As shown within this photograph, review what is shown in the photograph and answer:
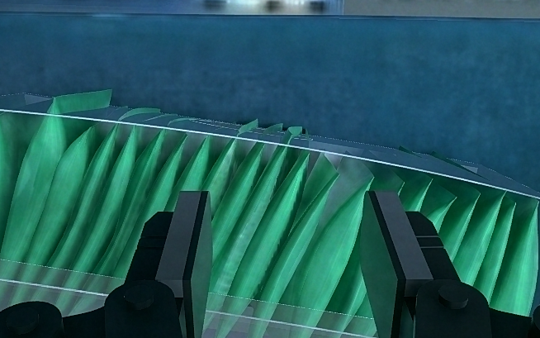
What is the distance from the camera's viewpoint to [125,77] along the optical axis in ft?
1.044

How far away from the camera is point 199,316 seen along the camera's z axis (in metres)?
0.129

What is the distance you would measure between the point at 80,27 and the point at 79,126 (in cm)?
7.6

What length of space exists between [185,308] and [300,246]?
0.441 feet

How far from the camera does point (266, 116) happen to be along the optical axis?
32.4cm

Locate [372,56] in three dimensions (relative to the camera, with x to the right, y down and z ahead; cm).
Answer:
(5.2, -5.7, 32.0)

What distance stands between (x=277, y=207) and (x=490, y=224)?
0.274ft

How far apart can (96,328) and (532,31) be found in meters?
0.284

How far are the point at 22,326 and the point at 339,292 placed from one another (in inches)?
6.98

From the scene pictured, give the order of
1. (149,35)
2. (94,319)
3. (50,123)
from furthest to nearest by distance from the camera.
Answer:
(149,35)
(50,123)
(94,319)

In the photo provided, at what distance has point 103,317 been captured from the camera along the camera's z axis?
11.2 cm

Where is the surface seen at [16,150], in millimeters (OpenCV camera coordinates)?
(-102, -7, 252)

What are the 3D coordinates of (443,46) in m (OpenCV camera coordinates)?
(0.088, -0.062, 0.320)

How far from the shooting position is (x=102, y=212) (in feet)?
0.802

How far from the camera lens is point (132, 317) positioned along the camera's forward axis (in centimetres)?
10.4

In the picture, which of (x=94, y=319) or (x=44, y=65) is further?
(x=44, y=65)

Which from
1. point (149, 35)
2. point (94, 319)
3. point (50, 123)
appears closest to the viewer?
point (94, 319)

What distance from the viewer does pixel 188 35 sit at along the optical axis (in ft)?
1.035

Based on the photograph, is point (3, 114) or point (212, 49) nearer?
point (3, 114)

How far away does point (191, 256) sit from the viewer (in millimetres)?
122

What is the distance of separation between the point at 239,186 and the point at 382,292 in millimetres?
121

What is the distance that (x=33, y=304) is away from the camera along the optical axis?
0.351 ft

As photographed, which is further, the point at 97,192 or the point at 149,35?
the point at 149,35
